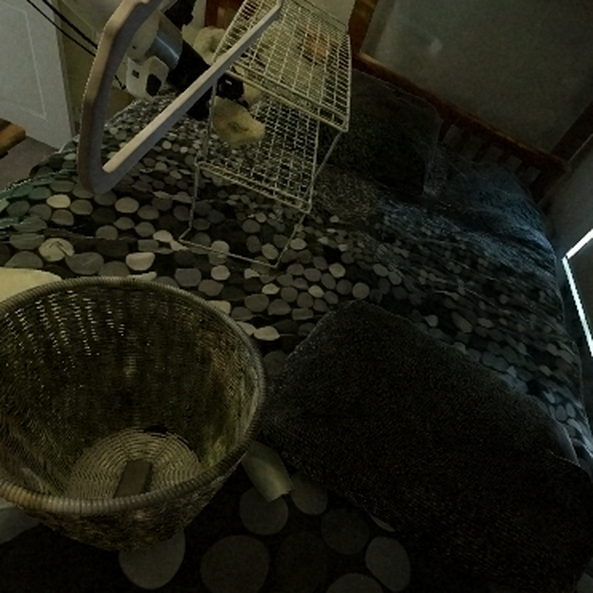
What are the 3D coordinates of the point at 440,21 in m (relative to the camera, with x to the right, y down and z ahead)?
(0.581, -1.051, 1.724)

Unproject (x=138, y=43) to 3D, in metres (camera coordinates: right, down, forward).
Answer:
(-0.241, -0.380, 0.719)

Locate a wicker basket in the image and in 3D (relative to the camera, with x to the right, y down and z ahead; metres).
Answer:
(10, 403), at (-0.306, 0.122, 0.442)

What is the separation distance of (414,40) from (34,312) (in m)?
1.86

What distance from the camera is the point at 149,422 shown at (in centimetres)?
62.4

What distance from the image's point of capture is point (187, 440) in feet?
2.03

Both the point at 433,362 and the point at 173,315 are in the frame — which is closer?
the point at 173,315

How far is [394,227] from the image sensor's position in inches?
48.43

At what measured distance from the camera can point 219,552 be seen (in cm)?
51.6

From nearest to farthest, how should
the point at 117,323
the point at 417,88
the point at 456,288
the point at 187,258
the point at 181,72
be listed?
the point at 117,323, the point at 181,72, the point at 187,258, the point at 456,288, the point at 417,88

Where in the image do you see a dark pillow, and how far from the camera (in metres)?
(339, 386), 0.639 metres

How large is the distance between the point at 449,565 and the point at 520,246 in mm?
1221

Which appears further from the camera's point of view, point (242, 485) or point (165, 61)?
point (165, 61)

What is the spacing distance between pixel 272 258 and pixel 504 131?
1332 mm

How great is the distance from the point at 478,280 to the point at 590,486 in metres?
0.73

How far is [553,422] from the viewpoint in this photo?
708 millimetres

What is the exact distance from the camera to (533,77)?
173.7 centimetres

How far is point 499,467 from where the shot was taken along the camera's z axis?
592mm

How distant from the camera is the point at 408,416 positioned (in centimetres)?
61.0

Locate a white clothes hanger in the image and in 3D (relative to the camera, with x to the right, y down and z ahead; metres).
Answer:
(114,31), at (-0.067, -0.097, 0.175)
